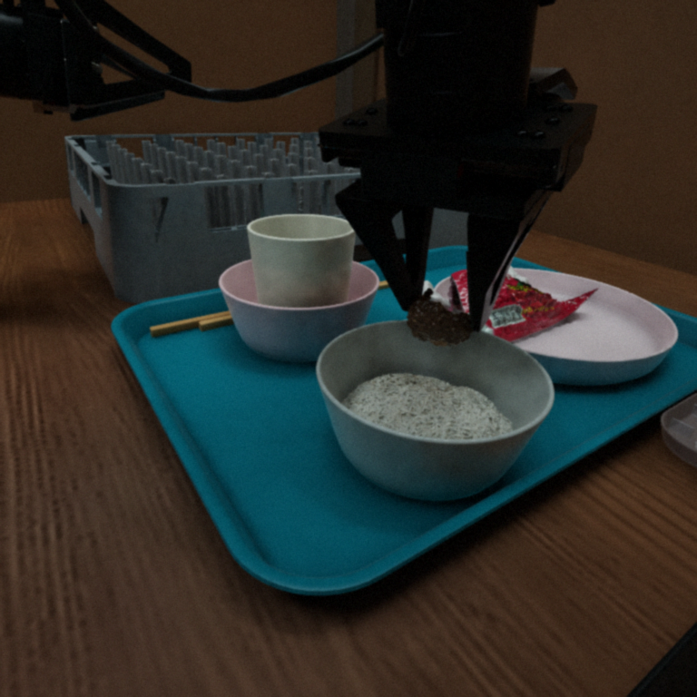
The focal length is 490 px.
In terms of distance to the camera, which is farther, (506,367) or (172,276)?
(172,276)

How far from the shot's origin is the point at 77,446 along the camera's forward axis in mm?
267

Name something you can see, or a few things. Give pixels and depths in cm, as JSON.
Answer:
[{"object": "brown food scrap", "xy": [436, 323], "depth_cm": 25.2}, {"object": "rice", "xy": [423, 405], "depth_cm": 25.2}]

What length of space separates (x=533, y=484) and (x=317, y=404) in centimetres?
13.6

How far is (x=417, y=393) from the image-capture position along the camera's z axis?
259 mm

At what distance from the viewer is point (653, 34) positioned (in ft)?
1.787

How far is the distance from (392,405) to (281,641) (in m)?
0.117

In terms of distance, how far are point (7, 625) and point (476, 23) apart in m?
0.269

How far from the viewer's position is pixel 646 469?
0.265 m

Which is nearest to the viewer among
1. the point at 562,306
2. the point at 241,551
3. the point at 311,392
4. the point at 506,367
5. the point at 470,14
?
the point at 470,14

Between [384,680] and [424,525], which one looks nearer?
[384,680]

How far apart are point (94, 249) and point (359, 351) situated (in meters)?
0.441

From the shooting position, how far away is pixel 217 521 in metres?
0.196

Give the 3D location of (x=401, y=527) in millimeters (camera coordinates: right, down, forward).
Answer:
(24, 81, 220)

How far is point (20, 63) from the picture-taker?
320 mm

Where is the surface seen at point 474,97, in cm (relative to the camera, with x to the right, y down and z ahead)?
(4.5, -9.1, 17.6)

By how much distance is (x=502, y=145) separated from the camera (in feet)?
0.560

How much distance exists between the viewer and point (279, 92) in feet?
0.686
